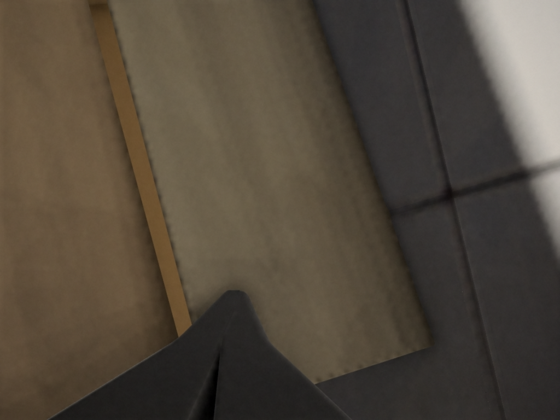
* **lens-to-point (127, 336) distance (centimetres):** 14.5
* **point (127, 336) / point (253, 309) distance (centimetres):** 3.6
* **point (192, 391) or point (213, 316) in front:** point (192, 391)
